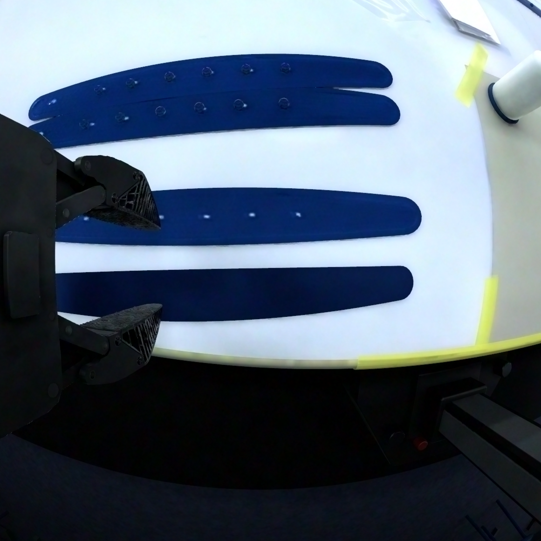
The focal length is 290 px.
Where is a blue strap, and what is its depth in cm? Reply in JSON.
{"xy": [184, 302], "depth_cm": 22.3}
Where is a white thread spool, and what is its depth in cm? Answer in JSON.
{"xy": [506, 97], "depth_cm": 20.0}
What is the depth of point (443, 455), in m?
0.87
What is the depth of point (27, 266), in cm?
5.8
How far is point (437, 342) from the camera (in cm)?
21.3
